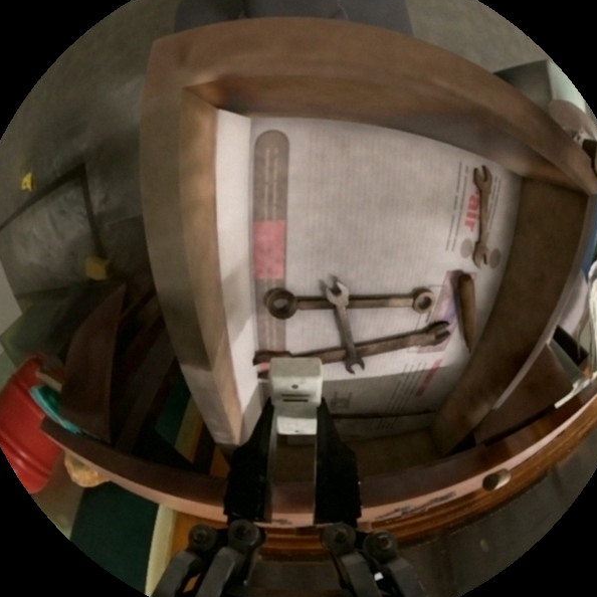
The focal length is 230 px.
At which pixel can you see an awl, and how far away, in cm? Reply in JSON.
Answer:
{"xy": [469, 339], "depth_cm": 17.8}

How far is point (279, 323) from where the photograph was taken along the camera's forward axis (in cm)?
18.4

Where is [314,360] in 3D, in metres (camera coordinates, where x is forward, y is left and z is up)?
(0.096, -0.006, -0.026)

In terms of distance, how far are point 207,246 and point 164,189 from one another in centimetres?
3.9

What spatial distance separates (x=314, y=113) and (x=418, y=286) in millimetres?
143

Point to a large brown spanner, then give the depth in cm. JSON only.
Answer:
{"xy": [399, 341], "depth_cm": 18.6}

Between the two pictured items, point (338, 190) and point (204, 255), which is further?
point (338, 190)

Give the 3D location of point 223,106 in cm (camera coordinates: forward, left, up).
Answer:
(8.1, 3.7, 9.1)

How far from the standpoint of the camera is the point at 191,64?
0.151 feet

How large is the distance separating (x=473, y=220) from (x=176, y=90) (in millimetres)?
199

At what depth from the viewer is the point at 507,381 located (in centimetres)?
14.6

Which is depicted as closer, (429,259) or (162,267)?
(162,267)

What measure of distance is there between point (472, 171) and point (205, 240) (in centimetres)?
18.4

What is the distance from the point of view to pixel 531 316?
0.124 m

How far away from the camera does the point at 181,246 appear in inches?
3.27

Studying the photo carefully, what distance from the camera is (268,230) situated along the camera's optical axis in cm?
14.9

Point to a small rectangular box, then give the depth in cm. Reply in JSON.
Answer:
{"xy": [303, 373], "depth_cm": 9.0}

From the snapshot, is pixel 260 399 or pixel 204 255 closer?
pixel 204 255

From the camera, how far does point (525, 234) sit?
0.125 meters

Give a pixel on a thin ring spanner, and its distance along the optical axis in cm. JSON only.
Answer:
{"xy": [369, 303], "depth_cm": 16.8}

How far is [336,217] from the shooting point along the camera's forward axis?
0.472 feet
